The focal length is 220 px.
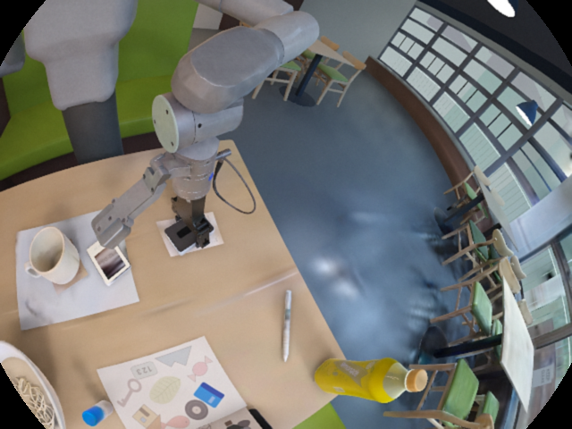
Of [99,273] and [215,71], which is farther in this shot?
[99,273]

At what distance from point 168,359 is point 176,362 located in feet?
0.047

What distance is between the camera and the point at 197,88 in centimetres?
13.9

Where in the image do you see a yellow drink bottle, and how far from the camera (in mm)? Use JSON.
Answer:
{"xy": [367, 383], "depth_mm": 230}

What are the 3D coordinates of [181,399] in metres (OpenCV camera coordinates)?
(-0.172, 0.307, 0.247)

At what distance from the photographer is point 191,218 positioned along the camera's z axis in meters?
0.325

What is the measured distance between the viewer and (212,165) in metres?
0.252

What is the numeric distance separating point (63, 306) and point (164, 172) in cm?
34.3

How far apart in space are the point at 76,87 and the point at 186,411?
0.686 metres

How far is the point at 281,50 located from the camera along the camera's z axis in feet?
0.814

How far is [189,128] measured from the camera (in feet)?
0.566

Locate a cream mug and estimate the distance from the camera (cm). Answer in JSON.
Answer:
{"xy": [54, 263], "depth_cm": 24.8}

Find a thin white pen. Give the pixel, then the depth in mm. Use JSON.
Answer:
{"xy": [286, 318], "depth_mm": 393}

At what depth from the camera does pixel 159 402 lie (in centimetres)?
22.8

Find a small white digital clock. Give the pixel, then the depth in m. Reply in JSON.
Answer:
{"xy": [103, 259], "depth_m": 0.305}

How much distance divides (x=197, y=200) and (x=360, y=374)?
1.157ft

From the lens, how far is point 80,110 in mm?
326

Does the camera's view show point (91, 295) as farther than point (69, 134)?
No

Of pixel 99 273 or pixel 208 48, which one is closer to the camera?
pixel 208 48

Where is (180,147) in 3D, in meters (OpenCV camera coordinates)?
(-0.097, -0.062, 0.181)

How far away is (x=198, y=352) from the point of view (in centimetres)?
30.7

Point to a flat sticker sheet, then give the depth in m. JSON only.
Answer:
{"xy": [189, 369], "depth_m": 0.284}
